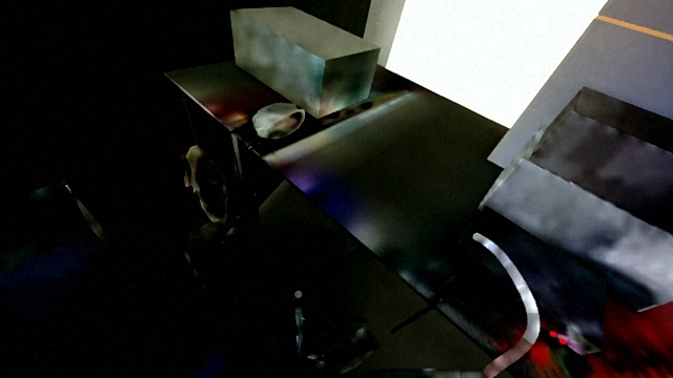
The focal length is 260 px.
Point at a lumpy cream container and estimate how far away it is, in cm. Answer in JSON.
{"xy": [207, 186], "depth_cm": 73.6}
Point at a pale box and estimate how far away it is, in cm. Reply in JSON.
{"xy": [287, 50], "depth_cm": 67.0}
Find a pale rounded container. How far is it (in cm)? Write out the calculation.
Location: (272, 120)
Endpoints: (252, 120), (303, 120)
Size in pixels = 303 - 252 = 51 px
Real size ≈ 12.4 cm
Distance from the camera = focal length · real size / size in pixels = 260 · 12.4 / 51 = 63.2 cm
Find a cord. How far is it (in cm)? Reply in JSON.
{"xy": [508, 266], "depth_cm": 38.9}
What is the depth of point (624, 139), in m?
0.371
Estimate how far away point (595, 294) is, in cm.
42.3
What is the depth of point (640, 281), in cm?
43.4
